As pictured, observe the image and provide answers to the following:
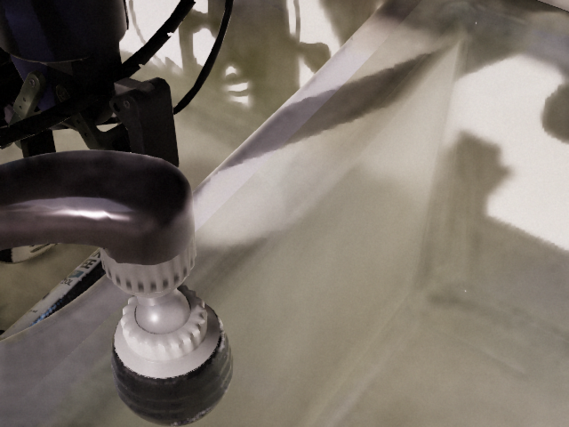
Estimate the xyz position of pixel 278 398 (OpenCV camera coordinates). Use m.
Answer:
(-0.004, 0.114, 0.602)

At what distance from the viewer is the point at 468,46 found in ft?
2.084

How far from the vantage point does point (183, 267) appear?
254mm

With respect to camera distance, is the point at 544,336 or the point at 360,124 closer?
the point at 360,124

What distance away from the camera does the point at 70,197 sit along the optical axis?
0.239 m

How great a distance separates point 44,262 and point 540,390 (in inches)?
14.79

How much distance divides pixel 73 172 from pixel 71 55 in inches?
12.04

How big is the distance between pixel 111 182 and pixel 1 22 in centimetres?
32.7

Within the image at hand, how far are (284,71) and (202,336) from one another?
49.5 centimetres

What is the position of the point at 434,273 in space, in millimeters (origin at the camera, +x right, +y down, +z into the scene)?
(116, 46, 759)

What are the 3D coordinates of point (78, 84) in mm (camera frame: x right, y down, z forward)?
(-117, -74, 559)

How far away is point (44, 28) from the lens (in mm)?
524

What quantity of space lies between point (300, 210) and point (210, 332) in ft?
0.830

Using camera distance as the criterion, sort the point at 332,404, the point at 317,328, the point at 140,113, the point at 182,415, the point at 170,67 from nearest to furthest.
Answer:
1. the point at 182,415
2. the point at 140,113
3. the point at 317,328
4. the point at 332,404
5. the point at 170,67

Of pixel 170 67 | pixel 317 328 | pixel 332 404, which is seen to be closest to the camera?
pixel 317 328

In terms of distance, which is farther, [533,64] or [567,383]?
[567,383]

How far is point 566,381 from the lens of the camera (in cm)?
71.8

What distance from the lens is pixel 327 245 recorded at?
0.573 m

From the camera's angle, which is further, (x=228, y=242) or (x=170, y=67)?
(x=170, y=67)

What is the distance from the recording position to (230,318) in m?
0.498

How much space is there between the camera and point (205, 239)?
1.608ft

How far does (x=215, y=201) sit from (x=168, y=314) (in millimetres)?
248

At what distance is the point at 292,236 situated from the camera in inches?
20.61
